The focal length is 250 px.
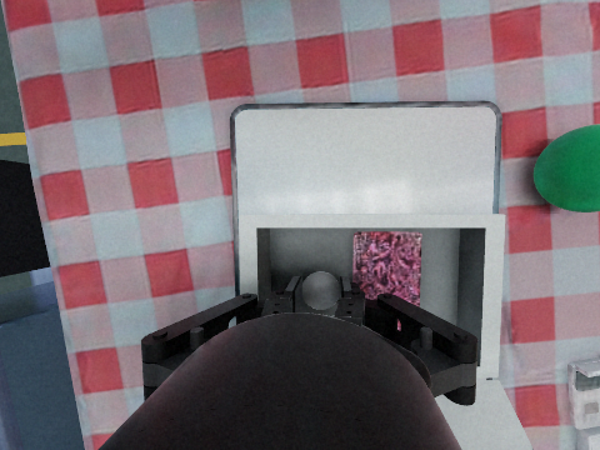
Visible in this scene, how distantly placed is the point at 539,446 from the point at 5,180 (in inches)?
25.65

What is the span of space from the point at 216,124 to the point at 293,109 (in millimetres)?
68

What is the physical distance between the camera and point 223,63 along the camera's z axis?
222 millimetres

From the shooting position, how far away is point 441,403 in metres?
0.154

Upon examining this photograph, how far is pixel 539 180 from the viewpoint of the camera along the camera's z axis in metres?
0.165

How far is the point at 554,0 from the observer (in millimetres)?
175

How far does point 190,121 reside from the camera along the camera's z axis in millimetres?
230

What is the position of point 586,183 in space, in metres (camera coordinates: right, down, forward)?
(0.190, -0.028, 0.137)

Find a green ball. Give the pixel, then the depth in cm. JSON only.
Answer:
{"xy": [581, 155], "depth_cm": 13.7}

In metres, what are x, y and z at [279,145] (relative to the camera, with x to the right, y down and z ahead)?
(-0.014, -0.068, 0.215)

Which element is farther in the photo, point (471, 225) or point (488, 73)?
point (488, 73)

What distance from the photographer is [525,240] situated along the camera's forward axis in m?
0.191

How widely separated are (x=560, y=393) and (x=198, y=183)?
380 mm

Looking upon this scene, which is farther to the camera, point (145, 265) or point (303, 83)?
point (145, 265)

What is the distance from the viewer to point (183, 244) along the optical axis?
23.9 centimetres

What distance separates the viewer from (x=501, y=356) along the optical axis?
200mm

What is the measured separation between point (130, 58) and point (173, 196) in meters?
0.122
